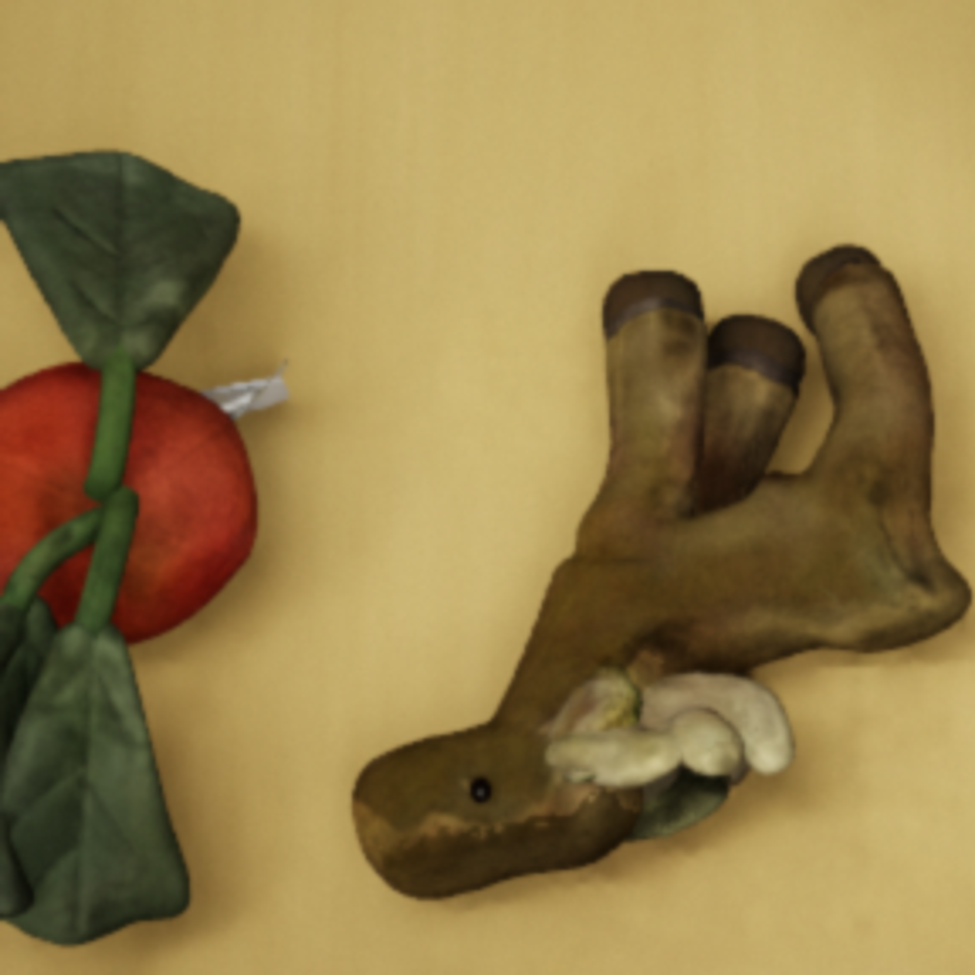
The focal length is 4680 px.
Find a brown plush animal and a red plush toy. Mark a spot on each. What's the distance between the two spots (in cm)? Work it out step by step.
Brown plush animal: at (587, 732), depth ≈ 118.6 cm
Red plush toy: at (170, 482), depth ≈ 121.5 cm
Offset across the image ≈ 12.7 cm
Depth offset = 121.5 − 118.6 = 2.9 cm
Distance = √(offset across the image² + depth offset²) = √(12.7² + 2.9²) = 13.0 cm
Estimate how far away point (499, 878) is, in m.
1.207
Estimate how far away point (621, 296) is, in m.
1.256
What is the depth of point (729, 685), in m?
1.204
